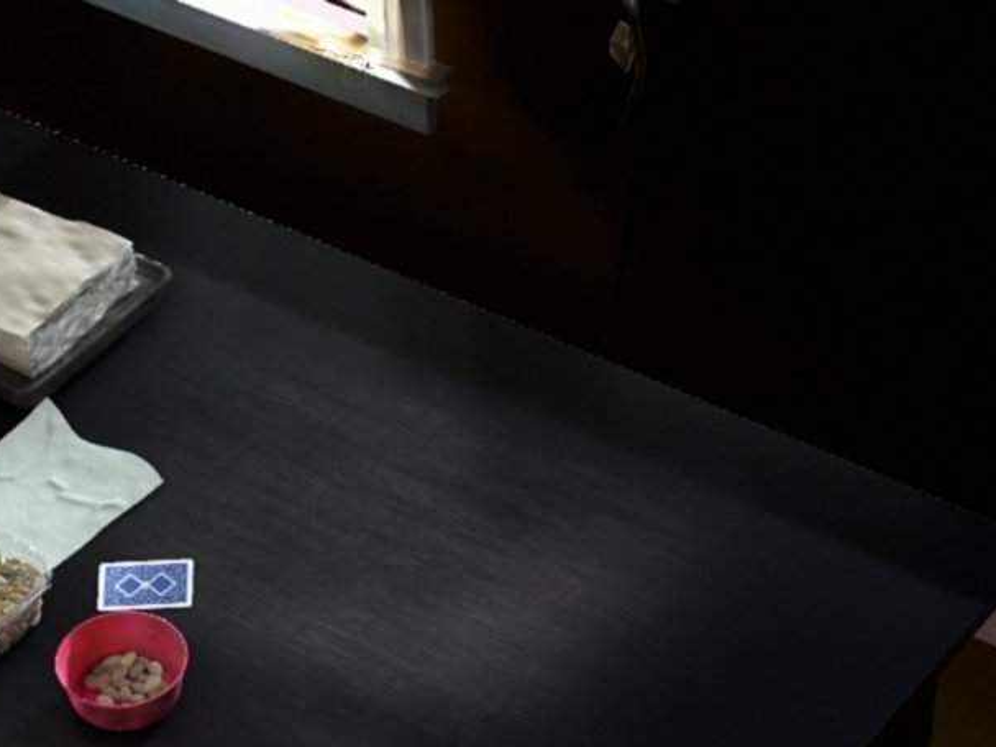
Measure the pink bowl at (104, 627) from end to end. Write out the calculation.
Actual span ≈ 11.6 cm
Edge pixels: (55, 670), (183, 670)
Span in pixels = 183 - 55 = 128 px
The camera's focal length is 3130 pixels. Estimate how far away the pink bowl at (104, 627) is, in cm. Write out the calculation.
Depth = focal length · actual span / span in pixels = 3130 · 11.6 / 128 = 283.7 cm
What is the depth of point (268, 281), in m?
3.227
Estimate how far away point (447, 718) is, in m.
2.775
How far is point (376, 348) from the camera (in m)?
3.137
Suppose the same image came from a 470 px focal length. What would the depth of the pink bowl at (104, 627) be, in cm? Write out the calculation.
Depth = focal length · actual span / span in pixels = 470 · 11.6 / 128 = 42.6 cm
